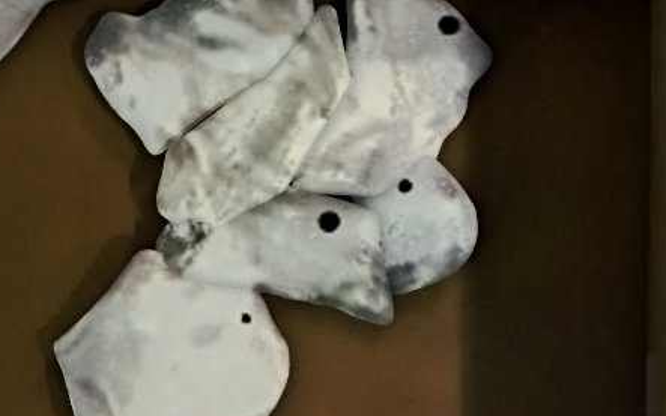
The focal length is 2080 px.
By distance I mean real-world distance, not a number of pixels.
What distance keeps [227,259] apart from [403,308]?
104 millimetres

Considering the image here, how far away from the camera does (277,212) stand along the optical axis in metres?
1.145

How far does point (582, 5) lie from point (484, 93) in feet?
0.254

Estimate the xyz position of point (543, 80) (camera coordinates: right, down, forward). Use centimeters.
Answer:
(12.1, -7.3, 119.0)

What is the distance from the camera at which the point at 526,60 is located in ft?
3.912

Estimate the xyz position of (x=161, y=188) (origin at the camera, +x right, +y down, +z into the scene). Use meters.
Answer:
(-0.094, -0.011, 1.151)

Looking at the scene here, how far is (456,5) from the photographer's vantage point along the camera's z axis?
1.206 metres

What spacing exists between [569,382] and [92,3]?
1.163 feet

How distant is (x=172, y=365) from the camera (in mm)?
1138

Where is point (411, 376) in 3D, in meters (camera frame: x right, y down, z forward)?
(0.043, 0.093, 1.162)

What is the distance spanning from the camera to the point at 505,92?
119.1cm

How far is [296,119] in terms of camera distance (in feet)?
3.761

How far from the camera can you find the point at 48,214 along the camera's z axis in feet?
3.963

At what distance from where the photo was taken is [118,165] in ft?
3.964

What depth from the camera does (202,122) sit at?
3.816 feet
